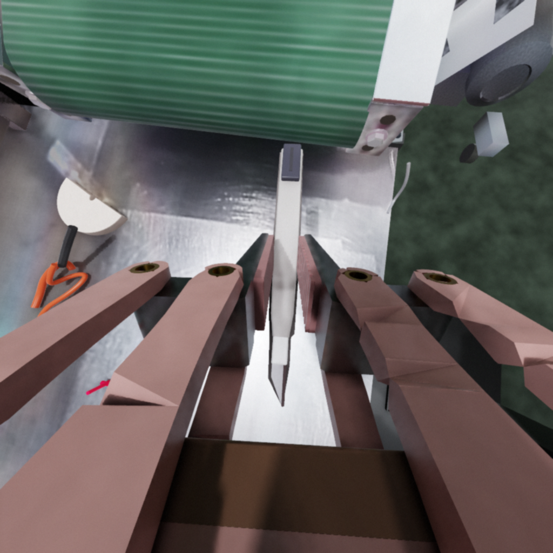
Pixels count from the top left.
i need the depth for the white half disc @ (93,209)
24.8 cm.
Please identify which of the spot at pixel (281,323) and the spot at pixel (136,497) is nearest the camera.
The spot at pixel (136,497).
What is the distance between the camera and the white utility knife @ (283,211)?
11.8 cm.
